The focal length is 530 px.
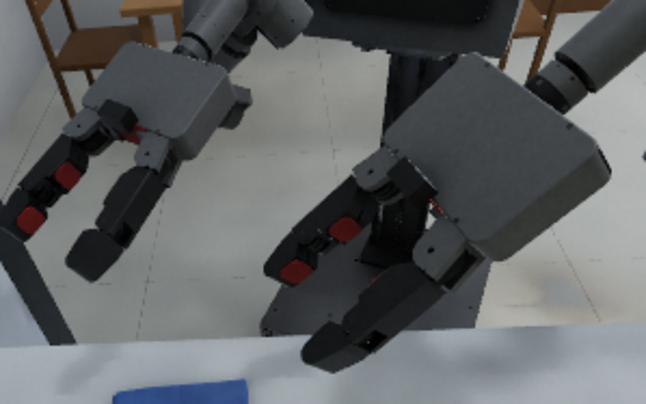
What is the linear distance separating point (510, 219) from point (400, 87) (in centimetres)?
87.3

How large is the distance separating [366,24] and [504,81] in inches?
17.22

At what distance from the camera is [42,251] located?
2.13m

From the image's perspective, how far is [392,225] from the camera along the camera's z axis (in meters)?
1.53

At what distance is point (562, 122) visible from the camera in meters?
0.46

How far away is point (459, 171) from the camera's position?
49.4 centimetres

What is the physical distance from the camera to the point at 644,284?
6.702 ft

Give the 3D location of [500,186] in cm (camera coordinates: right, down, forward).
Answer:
(13.8, -0.7, 46.3)

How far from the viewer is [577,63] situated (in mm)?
478

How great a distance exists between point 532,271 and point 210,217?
1293mm

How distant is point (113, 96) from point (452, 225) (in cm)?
45.1

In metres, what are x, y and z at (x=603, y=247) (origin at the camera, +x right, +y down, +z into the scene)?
(1.035, 0.198, 2.183)

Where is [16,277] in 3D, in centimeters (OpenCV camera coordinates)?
(-56.4, 13.9, 89.5)

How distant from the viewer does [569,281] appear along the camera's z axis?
2.04 metres

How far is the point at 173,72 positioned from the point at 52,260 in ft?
5.76

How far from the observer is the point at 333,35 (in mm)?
932

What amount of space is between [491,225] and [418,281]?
73mm

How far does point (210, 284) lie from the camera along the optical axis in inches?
78.93
